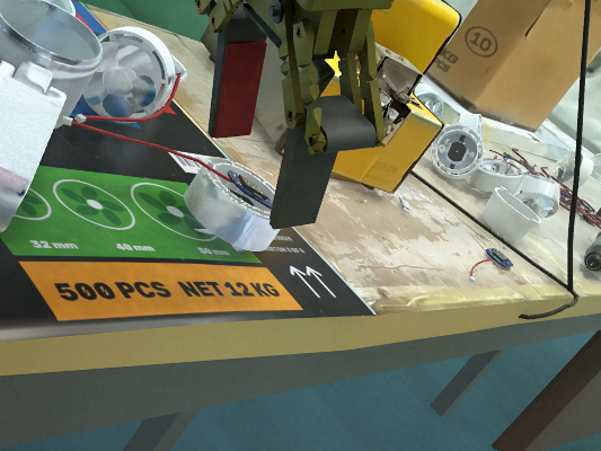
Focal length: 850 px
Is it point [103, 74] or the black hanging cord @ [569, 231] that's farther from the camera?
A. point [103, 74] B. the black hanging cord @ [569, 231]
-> B. the black hanging cord @ [569, 231]
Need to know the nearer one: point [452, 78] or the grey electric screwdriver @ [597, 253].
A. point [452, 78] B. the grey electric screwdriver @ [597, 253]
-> B. the grey electric screwdriver @ [597, 253]
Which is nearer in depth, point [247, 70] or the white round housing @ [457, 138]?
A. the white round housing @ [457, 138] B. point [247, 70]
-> B. point [247, 70]
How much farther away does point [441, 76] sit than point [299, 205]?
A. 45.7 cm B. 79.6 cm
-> B. 79.6 cm
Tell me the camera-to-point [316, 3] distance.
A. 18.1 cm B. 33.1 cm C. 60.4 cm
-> B. 33.1 cm
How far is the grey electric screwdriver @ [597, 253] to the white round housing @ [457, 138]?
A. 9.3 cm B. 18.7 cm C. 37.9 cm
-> B. 18.7 cm
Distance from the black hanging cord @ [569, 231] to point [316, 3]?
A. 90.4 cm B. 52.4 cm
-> B. 52.4 cm
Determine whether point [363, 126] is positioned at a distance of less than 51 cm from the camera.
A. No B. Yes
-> B. Yes
